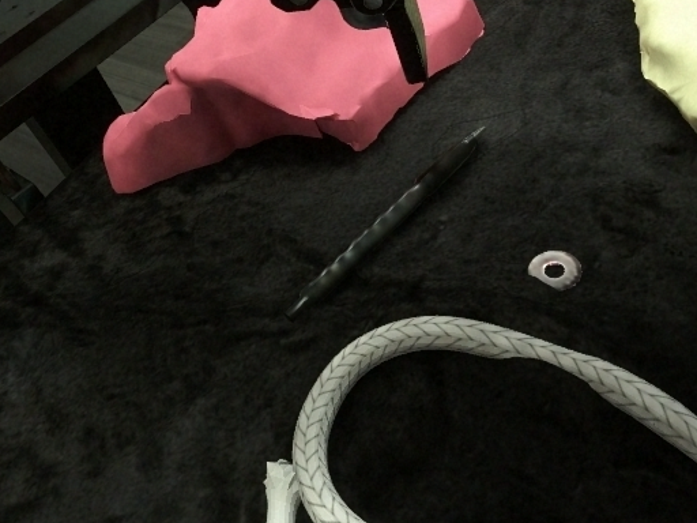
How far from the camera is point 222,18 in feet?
1.25

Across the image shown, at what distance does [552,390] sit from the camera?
272mm

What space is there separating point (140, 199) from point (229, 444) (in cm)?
17.5

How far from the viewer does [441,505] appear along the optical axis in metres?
0.27

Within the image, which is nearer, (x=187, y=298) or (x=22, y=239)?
(x=187, y=298)

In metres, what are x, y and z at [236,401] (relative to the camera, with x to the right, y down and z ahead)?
(-0.048, 0.060, 0.316)

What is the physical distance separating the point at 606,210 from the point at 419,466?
0.14 m

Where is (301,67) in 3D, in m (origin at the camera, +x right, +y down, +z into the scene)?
(-0.024, -0.101, 0.384)

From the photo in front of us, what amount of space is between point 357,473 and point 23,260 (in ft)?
0.78

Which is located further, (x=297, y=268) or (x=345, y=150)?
(x=345, y=150)

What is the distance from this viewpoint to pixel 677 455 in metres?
0.26

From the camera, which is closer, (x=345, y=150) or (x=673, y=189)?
(x=673, y=189)

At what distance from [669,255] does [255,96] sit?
0.21 m

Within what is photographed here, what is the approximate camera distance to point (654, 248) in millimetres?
311

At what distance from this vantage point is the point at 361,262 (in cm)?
34.7

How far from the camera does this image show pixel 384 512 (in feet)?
0.88

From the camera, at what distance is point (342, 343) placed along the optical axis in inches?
12.62
